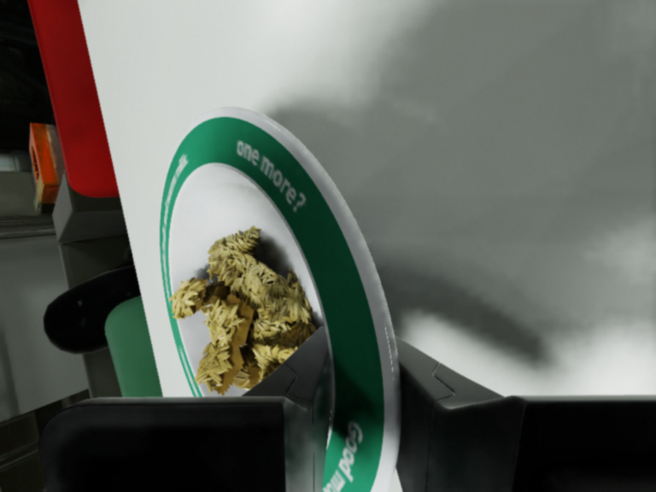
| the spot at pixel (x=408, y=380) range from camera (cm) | 6.7 |
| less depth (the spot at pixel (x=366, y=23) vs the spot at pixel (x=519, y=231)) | spot at pixel (x=519, y=231) |
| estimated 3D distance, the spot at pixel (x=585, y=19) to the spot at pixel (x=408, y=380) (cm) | 10.4 |
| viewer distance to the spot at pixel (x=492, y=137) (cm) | 9.7 |
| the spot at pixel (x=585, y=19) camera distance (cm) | 7.9 |
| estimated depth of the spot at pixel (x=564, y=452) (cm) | 3.6 |
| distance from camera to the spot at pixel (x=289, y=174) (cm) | 8.2 |
